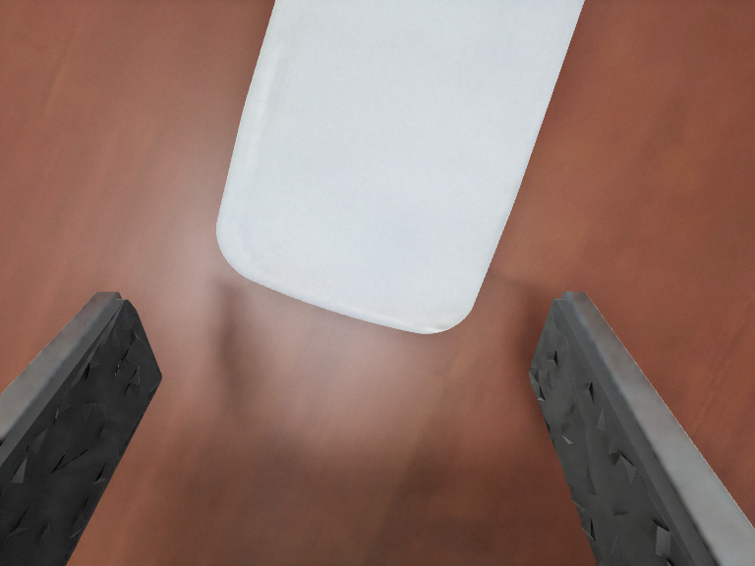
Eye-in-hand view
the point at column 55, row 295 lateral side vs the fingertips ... left
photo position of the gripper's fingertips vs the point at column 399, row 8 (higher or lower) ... lower
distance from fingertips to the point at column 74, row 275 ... 9 cm
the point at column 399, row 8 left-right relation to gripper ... right
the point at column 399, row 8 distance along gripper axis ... 3 cm
